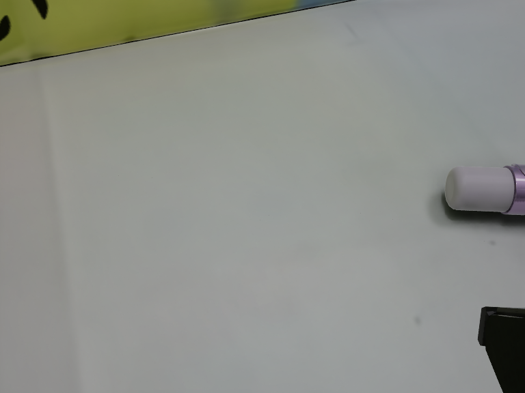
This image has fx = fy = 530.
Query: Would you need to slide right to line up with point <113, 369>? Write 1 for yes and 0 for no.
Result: 0
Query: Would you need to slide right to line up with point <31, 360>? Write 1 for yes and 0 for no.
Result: 0
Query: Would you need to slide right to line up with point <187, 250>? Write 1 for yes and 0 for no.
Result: 0
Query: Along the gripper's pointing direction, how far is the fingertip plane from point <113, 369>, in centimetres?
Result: approximately 14.8 centimetres
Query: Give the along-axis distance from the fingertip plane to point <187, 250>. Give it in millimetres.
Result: approximately 203 millimetres
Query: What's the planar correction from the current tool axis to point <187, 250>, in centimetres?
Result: left by 3.1 centimetres, down by 6.0 centimetres
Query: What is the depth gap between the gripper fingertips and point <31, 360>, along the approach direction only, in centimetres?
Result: approximately 15.0 centimetres
